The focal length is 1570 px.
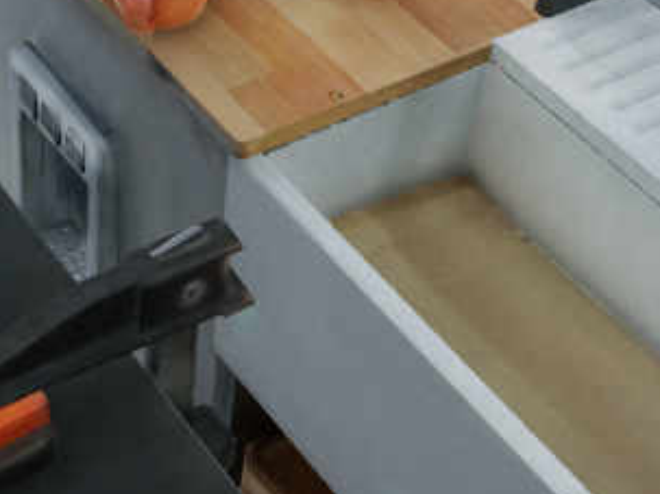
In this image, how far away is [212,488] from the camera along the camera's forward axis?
44.7 centimetres

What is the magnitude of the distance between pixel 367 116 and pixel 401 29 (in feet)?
0.195

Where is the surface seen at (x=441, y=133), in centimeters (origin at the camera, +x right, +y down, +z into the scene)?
(6.0, -6.1, 84.7)

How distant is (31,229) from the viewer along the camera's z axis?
1.668ft

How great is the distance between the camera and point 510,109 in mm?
831

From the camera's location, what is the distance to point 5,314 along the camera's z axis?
483 mm

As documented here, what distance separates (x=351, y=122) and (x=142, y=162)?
0.456 feet

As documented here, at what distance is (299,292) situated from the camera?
75.6 cm

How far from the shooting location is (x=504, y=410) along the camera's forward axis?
0.667 metres

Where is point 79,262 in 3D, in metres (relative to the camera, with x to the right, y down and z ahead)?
(-0.163, 0.010, 1.024)

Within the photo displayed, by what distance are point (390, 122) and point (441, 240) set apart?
73 millimetres

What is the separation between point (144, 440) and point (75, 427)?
0.81 inches

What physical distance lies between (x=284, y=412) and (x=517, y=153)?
18.5cm

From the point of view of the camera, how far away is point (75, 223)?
41.28 inches

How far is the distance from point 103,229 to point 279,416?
174mm

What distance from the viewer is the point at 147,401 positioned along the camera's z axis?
1.528 ft

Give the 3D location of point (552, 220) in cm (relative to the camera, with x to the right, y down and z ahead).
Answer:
(11.8, -1.4, 83.9)

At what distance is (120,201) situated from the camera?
91.3 centimetres
